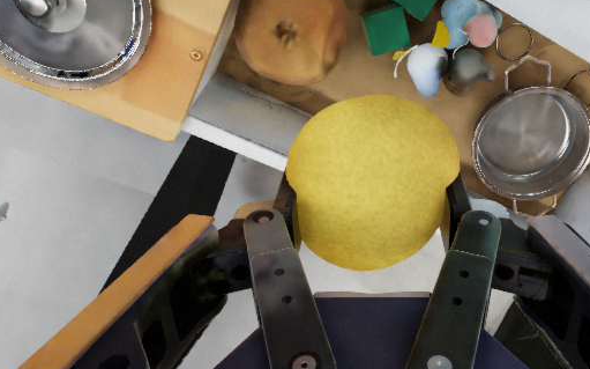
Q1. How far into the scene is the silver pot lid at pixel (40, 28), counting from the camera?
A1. 0.262 meters.

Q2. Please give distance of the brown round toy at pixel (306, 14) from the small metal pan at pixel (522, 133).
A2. My estimate is 0.216 meters.

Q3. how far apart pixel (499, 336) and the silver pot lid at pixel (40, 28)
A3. approx 1.191 meters

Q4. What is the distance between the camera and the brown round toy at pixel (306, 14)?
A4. 0.284 meters or so.

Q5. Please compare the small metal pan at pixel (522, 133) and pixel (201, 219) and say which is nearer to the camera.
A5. Pixel (201, 219), I think.

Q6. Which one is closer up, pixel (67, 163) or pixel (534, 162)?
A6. Pretty sure it's pixel (534, 162).

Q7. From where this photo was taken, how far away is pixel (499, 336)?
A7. I'd say 1.142 meters.

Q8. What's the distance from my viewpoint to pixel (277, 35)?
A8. It's about 0.289 meters away.

